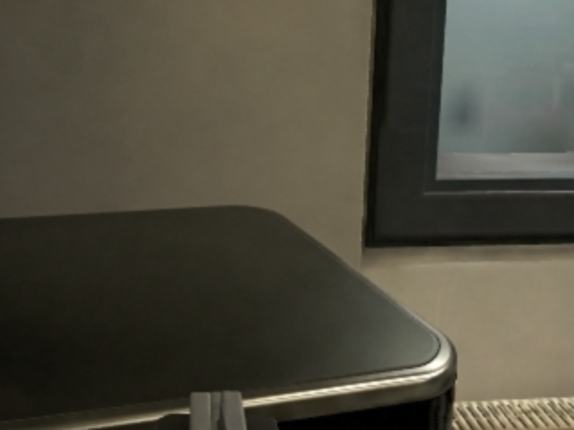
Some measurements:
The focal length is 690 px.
distance from camera to pixel 517,315 (centimeters):
91.0
distance from camera to pixel 51,355 (centimeters):
22.5
pixel 339,126 distance from viewpoint (centimeters):
67.9
pixel 299,117 depth estimate (centimeters):
66.8
pixel 170,9 to pixel 243,184 straight line (centimeters):
18.2
range to pixel 170,9 (centimeters):
61.0
distance camera to pixel 243,184 (centimeters):
67.6
